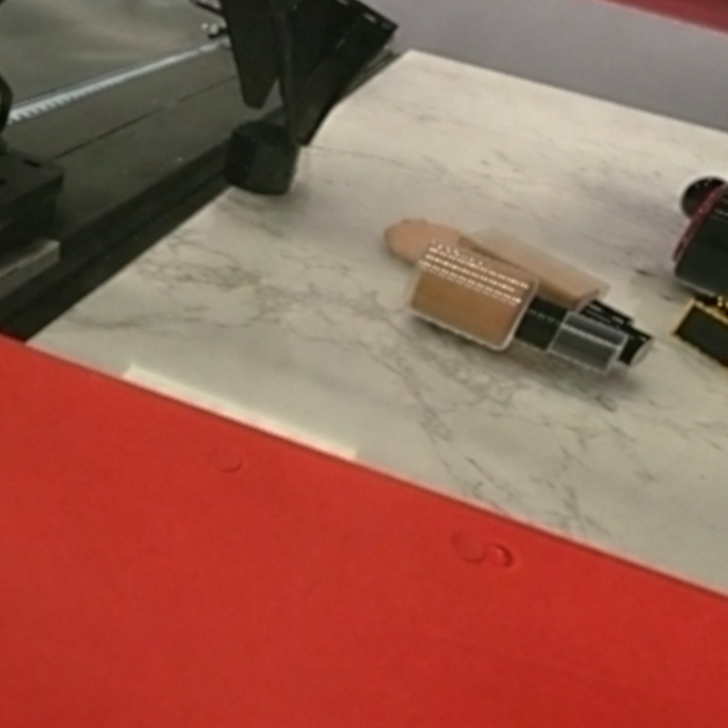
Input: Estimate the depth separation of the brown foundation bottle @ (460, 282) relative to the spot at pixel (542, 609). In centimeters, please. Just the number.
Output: 14.9
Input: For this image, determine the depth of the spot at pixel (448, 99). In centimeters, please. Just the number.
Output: 83.6
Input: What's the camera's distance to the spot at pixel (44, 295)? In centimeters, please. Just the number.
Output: 33.2
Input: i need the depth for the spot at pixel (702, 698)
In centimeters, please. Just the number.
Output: 21.4
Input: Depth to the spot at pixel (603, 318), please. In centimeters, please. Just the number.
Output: 38.9
